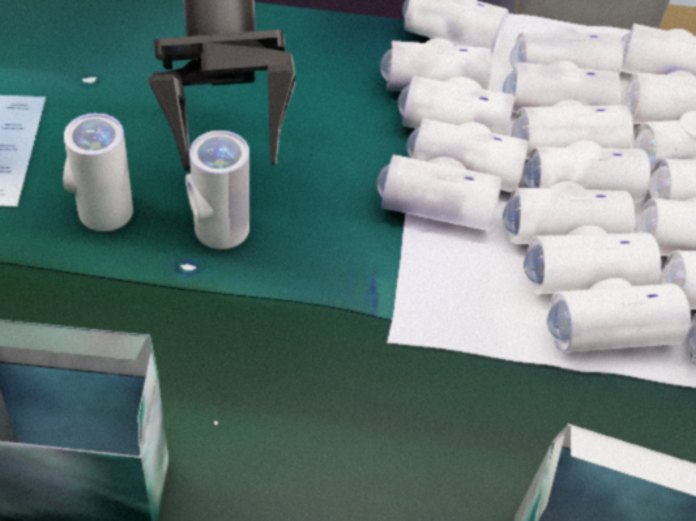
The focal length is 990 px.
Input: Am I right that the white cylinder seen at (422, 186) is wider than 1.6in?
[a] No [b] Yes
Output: b
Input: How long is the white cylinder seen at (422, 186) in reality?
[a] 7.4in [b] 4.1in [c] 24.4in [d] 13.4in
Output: b
